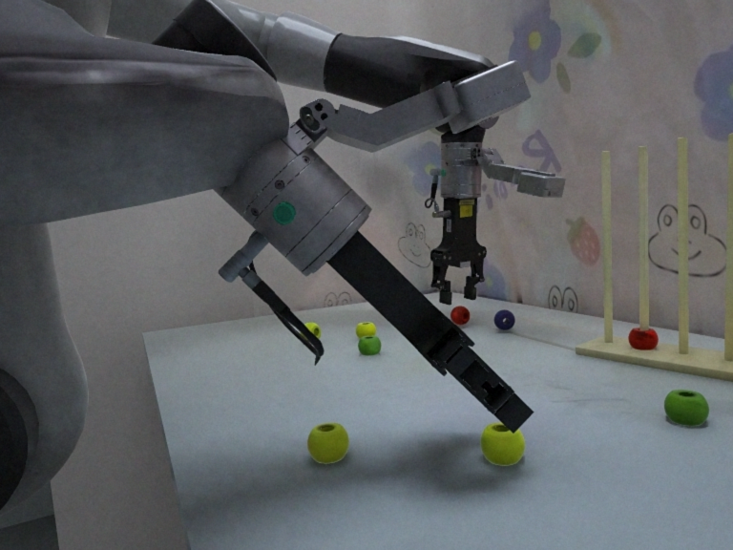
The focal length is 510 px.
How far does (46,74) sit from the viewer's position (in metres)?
0.179

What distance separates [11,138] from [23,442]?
17.9 centimetres

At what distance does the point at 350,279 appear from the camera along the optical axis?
0.286 metres

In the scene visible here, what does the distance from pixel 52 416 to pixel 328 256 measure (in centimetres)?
19.5

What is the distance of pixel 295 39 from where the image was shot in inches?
26.51

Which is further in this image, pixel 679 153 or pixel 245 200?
pixel 679 153

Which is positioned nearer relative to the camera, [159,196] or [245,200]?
[159,196]

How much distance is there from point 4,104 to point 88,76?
0.095ft

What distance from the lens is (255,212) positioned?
0.279 metres

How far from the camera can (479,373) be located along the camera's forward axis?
10.97 inches

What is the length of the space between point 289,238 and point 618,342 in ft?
1.425

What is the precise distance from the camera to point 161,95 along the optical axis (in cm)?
20.8

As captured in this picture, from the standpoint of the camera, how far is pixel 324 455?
13.17 inches

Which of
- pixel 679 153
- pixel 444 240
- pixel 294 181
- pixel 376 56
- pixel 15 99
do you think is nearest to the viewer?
pixel 15 99

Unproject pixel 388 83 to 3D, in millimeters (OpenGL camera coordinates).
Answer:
(30, 250, -660)

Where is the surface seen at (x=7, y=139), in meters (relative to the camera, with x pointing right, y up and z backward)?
(-0.123, 0.046, -0.179)

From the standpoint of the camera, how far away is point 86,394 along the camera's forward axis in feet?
1.152

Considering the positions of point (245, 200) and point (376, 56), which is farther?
point (376, 56)

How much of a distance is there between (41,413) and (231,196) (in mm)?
172

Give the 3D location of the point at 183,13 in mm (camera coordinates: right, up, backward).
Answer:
(-94, 134, -264)

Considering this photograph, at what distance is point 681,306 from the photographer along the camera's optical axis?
0.485 metres

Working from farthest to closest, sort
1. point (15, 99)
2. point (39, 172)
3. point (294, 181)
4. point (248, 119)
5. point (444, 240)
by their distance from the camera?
point (444, 240) > point (294, 181) > point (248, 119) > point (39, 172) > point (15, 99)

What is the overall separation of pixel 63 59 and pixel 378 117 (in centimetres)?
15.2
